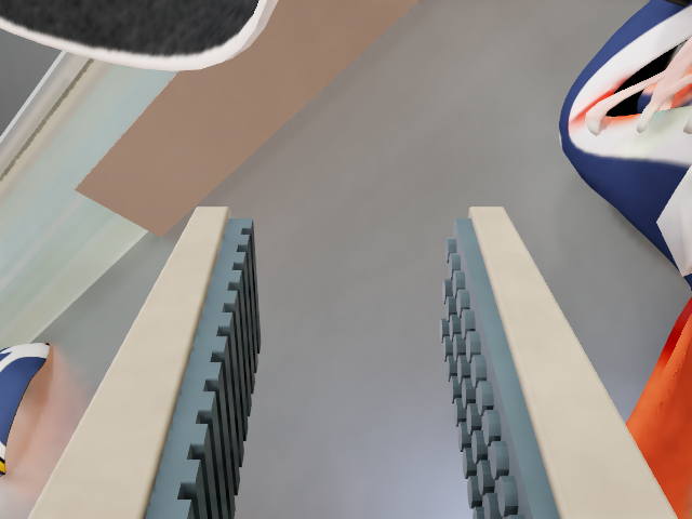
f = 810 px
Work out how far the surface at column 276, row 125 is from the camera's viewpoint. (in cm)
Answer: Roughly 81.3 cm.
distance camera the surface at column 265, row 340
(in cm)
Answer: Roughly 61.2 cm.
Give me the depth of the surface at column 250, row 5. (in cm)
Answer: Roughly 12.1 cm.
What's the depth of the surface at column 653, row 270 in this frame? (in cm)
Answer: Roughly 35.1 cm.
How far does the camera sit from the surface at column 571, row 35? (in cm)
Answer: Roughly 48.7 cm.
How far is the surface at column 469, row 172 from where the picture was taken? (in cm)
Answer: Roughly 50.2 cm.
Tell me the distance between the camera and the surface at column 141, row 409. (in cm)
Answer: Roughly 6.8 cm.
